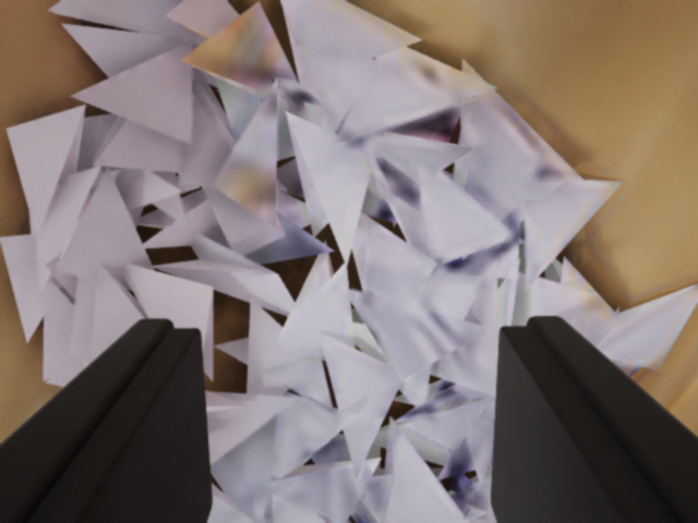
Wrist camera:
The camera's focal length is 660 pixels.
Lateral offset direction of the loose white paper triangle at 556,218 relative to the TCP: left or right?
right

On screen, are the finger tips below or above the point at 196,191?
below

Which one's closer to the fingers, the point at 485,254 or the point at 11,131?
point at 485,254

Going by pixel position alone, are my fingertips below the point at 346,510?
no

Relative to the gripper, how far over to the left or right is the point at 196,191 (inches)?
1.1 left

